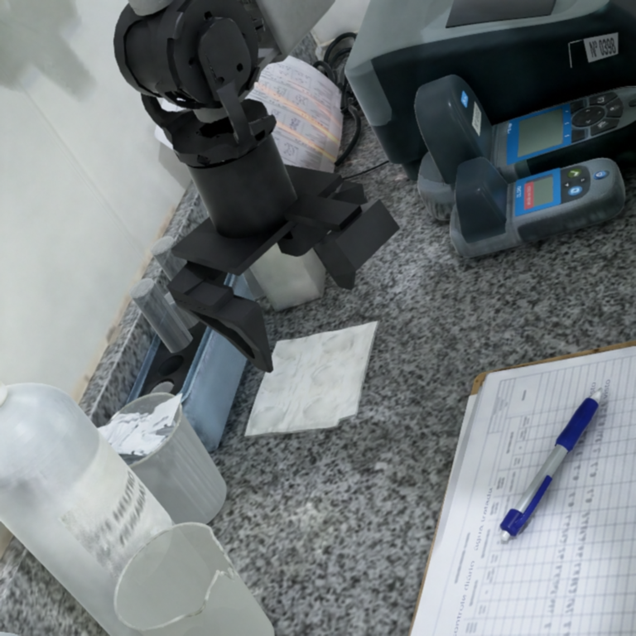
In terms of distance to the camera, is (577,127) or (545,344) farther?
(577,127)

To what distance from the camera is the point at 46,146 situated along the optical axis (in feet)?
2.975

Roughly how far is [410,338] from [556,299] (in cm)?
12.9

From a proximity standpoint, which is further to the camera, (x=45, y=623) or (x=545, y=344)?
(x=545, y=344)

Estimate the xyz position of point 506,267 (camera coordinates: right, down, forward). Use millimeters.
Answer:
(164, -44, 904)

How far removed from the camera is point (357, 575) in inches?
28.23

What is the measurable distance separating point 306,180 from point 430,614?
11.41 inches

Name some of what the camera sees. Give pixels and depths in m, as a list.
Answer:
- white folded paper towel [303,384]: 0.905 m
- grey handheld meter [604,190]: 0.869 m

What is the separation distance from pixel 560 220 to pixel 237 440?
33.4 centimetres

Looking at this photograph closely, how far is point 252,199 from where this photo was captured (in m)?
0.639

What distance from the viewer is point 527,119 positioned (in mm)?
988

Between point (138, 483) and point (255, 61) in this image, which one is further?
point (138, 483)

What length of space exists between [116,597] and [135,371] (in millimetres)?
269

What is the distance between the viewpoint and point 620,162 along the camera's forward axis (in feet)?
3.019

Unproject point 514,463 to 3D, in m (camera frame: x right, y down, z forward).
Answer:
(0.134, 0.099, 0.709)

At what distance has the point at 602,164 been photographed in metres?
0.898

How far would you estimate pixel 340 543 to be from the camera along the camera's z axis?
74.7 cm

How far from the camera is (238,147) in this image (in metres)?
0.607
